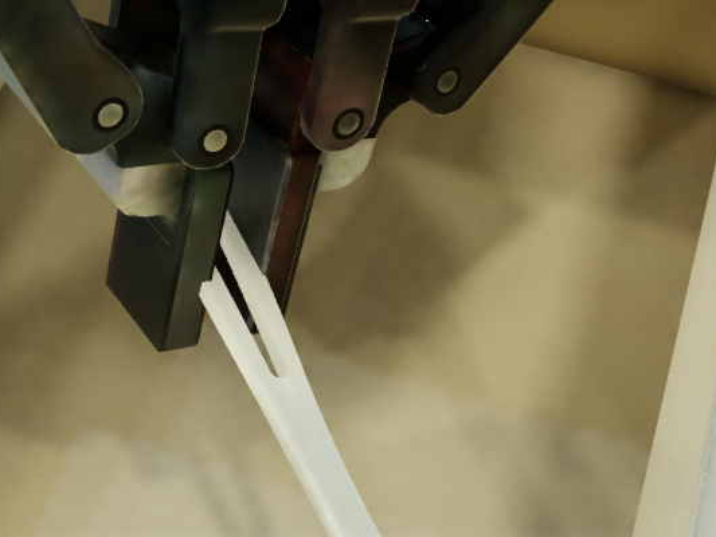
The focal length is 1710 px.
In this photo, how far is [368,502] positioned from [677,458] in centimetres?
18.7

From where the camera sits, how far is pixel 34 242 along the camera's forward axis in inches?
14.29

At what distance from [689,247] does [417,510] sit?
9.1 centimetres

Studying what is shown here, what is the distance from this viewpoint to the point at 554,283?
36.7 centimetres

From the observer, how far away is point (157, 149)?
261 millimetres

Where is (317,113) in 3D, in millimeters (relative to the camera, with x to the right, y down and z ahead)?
(-6, -24, 269)

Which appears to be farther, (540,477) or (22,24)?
(540,477)

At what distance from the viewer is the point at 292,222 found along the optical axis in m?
0.282

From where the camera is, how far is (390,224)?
37.3 centimetres

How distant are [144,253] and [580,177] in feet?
0.441

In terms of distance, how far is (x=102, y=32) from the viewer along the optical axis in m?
0.258

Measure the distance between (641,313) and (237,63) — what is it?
0.141m

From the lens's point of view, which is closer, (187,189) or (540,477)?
(187,189)

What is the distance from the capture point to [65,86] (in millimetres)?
238

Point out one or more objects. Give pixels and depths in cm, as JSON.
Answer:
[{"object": "spoon", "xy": [319, 453], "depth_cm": 26.7}]

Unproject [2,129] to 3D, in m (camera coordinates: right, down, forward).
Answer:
(-0.079, -0.031, 0.381)

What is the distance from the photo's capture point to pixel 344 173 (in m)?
0.286

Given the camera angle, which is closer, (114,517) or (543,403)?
(114,517)
